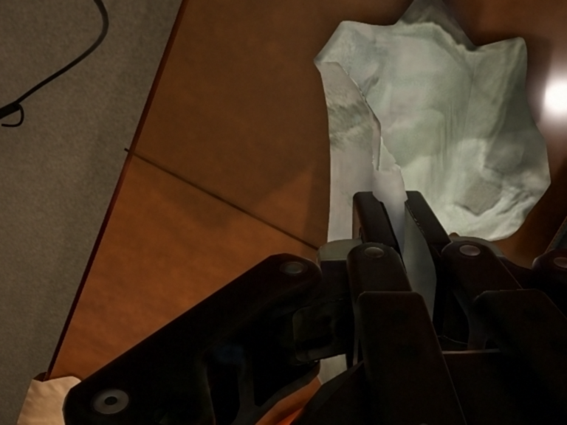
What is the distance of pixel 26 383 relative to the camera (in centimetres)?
150.9

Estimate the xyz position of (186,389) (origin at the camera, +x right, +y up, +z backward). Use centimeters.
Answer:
(-1.5, -2.7, -8.7)

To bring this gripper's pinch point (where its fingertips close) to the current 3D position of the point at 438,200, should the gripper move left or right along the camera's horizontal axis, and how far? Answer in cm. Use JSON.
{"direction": "right", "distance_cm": 3.2}

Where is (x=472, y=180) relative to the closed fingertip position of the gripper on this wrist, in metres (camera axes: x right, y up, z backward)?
(0.044, 0.016, -0.054)

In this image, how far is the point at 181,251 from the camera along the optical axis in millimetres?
276

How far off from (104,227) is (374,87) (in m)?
0.156

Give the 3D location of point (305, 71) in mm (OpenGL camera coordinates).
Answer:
(9, 57, -227)

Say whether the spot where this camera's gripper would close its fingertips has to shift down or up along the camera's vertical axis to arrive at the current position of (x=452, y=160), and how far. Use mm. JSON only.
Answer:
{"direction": "up", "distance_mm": 23}

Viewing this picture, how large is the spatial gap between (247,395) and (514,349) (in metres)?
0.049

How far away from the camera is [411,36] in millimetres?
197

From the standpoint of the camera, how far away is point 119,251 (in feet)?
0.935

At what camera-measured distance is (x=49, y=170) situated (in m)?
1.218

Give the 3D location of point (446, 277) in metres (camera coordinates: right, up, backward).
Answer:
(0.035, -0.014, -0.122)

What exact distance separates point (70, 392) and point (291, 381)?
49 millimetres

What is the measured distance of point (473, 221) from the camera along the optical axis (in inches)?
9.05

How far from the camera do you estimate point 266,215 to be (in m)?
0.257

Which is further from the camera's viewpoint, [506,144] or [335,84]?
[506,144]

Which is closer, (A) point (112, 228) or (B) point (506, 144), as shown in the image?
(B) point (506, 144)

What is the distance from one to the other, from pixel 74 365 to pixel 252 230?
147 mm

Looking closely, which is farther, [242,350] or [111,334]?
[111,334]

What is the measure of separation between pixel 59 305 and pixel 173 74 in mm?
1265

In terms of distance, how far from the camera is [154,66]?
106.7cm

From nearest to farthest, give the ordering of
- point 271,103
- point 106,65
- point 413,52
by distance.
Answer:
point 413,52 → point 271,103 → point 106,65

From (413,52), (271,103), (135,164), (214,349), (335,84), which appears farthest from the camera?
(135,164)

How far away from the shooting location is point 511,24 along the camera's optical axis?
0.203 meters

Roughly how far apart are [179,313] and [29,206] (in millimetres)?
1109

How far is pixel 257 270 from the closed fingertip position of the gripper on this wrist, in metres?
0.064
